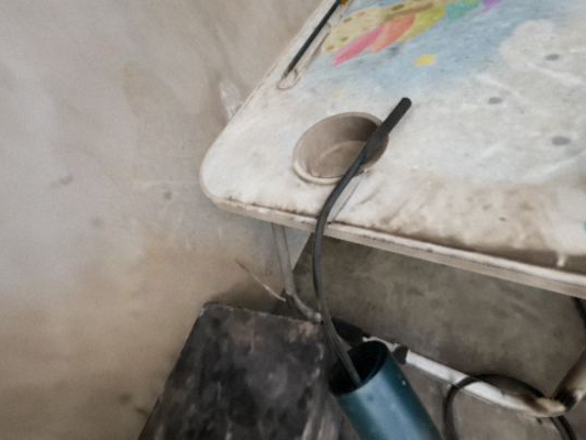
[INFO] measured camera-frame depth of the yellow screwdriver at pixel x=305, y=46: 31 centimetres.
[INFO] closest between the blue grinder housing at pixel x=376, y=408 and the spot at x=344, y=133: The blue grinder housing at pixel x=376, y=408.
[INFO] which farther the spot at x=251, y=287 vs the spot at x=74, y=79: The spot at x=251, y=287.
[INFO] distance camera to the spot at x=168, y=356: 30 centimetres.
